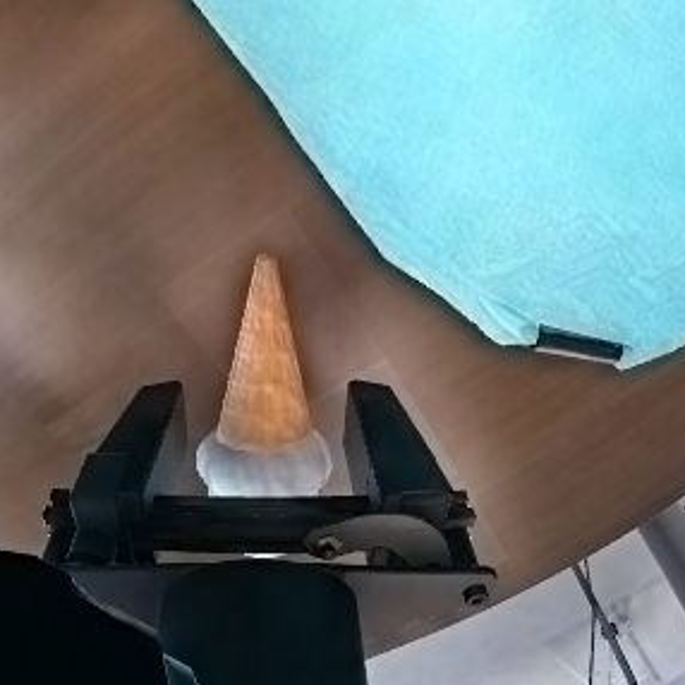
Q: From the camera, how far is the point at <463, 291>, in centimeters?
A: Roughly 17.1 centimeters from the viewpoint.
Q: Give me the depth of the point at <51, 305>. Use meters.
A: 0.163 meters or so.
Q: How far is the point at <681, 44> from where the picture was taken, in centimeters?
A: 14.2 centimeters from the camera.
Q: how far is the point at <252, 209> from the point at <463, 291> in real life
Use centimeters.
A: Roughly 6.9 centimeters.
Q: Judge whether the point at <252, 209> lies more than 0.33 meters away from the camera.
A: no
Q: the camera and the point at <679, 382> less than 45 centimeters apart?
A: yes
